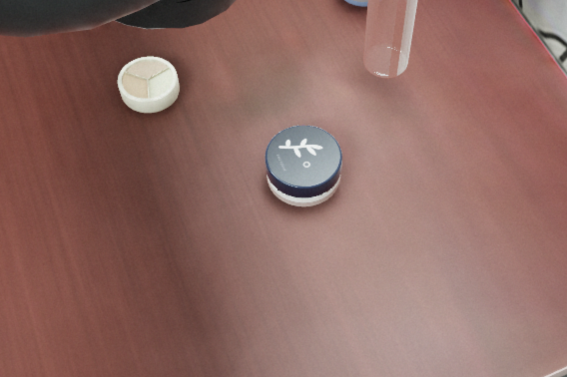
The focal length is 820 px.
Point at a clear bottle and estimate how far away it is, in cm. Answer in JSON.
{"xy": [382, 16], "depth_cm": 60.6}
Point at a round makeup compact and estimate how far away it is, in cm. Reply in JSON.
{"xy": [152, 85], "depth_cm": 62.6}
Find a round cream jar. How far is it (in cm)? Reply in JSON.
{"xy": [294, 201], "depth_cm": 59.2}
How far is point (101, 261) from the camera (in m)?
0.56
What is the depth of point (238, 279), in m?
0.56
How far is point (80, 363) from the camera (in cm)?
52.7
